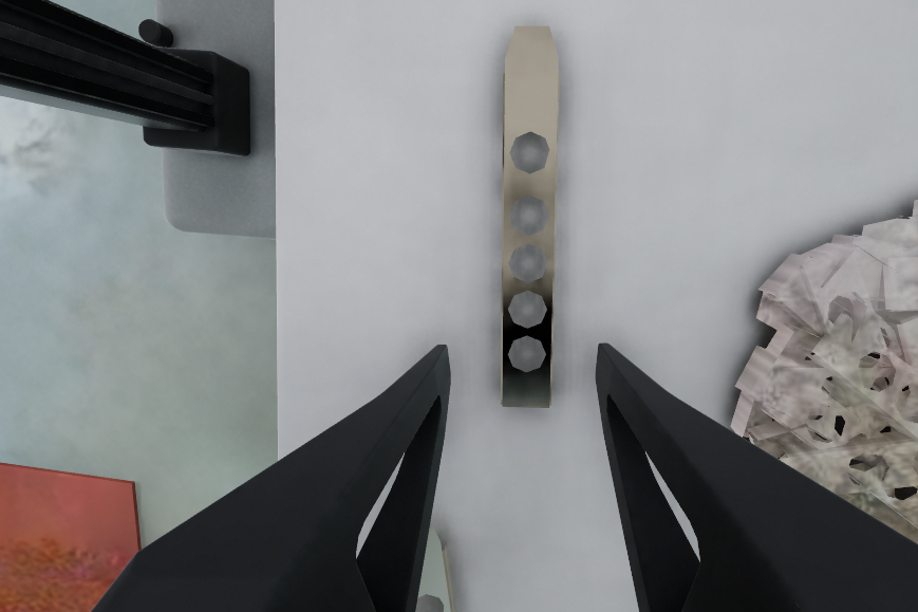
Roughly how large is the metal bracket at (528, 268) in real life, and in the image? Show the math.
True span ~ 11.8 cm
Opposite edges: (527, 407), (532, 26)
Span in pixels = sqrt((532 - 527)**2 + (407 - 26)**2) = 381 px
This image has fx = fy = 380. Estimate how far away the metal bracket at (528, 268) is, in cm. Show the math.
Depth = focal length * true span / span in pixels = 380 * 11.8 / 381 = 11.8 cm
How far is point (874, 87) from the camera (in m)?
0.118
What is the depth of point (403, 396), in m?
0.079
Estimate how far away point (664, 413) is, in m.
0.070
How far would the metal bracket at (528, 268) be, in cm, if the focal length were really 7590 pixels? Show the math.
Depth = focal length * true span / span in pixels = 7590 * 11.8 / 381 = 235.1 cm
